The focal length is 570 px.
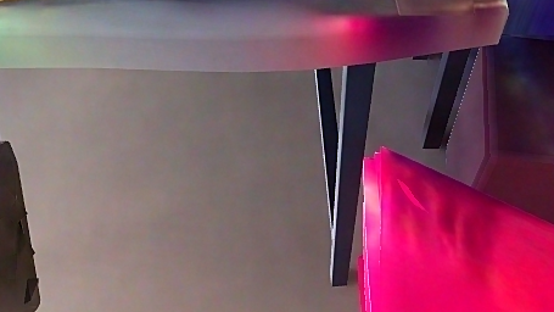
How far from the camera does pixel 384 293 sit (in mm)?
416

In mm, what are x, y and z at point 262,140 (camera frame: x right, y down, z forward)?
(-31, -33, 1347)

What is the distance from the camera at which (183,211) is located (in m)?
1.246

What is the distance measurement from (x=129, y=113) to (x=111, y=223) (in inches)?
11.84

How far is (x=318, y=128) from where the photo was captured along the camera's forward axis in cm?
136.0

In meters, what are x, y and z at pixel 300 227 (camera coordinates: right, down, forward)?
(0.052, 0.154, 1.207)

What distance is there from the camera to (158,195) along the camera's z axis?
1.273m

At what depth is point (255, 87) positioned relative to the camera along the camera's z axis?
56.95 inches

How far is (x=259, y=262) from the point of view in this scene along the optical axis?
3.819 ft

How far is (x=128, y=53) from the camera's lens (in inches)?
19.95

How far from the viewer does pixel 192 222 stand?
4.032 ft

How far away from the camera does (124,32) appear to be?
0.492 meters

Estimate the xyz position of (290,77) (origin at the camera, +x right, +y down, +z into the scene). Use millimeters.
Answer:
(38, -197, 1461)
